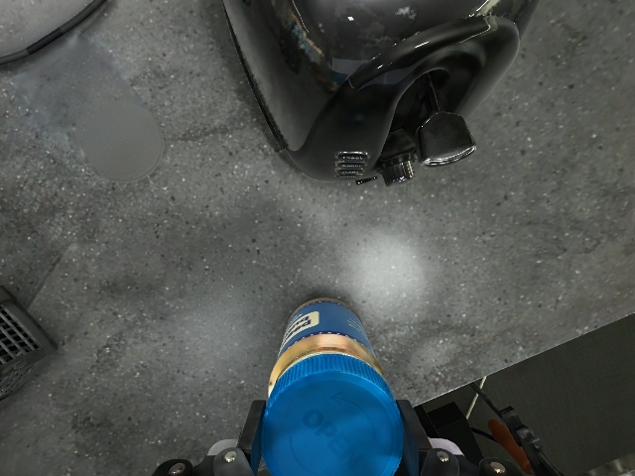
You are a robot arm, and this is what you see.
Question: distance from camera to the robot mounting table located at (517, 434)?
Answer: approximately 0.355m

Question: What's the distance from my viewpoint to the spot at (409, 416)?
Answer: approximately 0.147m

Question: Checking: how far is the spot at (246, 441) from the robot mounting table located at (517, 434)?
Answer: approximately 0.376m

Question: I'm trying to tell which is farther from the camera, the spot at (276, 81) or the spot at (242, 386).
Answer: the spot at (242, 386)

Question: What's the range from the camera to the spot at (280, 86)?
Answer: approximately 0.145m

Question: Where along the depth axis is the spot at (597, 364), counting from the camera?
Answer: approximately 1.276m

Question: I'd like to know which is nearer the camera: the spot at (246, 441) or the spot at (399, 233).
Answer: the spot at (246, 441)

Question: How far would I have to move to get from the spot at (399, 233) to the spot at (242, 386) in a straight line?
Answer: approximately 0.212m

